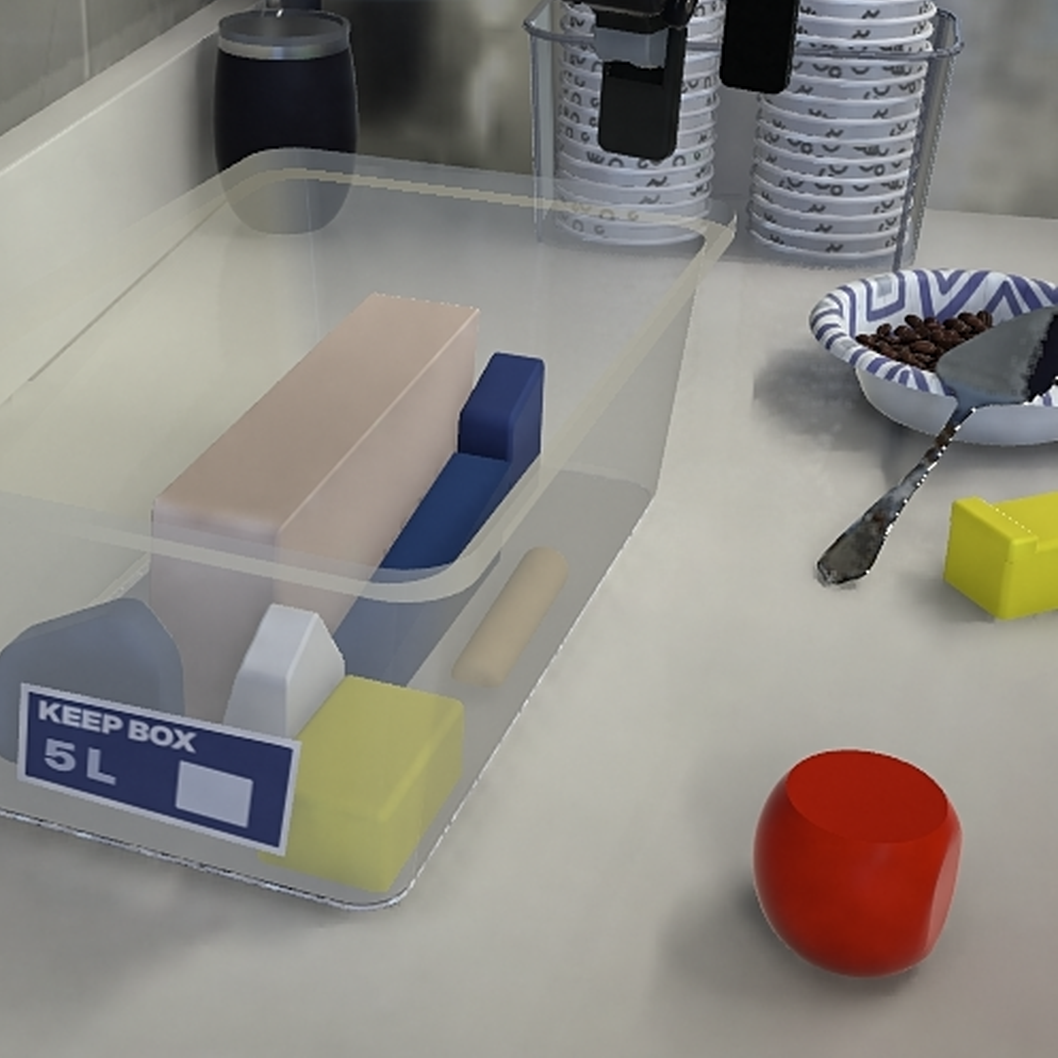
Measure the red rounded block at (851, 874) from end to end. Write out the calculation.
Physical span: about 5.9 cm
Edge pixels: (832, 972), (876, 753)
Apparent span = sqrt((876 - 832)^2 + (972 - 753)^2) = 223 px
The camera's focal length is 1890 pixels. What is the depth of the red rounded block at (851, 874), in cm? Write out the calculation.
Depth = focal length * physical span / apparent span = 1890 * 5.9 / 223 = 50.0 cm
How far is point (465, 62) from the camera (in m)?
1.144
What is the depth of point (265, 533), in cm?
57.2
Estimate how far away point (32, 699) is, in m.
0.528
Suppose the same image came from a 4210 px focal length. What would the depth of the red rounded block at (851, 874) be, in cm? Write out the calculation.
Depth = focal length * physical span / apparent span = 4210 * 5.9 / 223 = 111.4 cm
